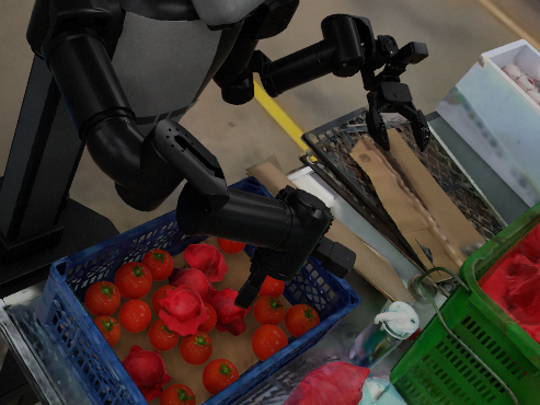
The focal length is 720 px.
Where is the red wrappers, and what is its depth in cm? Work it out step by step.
Location: (320, 396)
Edges: (294, 389), (356, 404)
Span in the image = √((356 − 294)² + (404 − 389)²) = 64 px
Real span ≈ 12.4 cm
Distance from the camera = focal length × real span ÷ span in the image = 720 × 12.4 ÷ 64 = 139.5 cm
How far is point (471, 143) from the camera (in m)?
2.193
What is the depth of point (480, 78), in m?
2.124
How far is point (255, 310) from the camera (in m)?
1.414
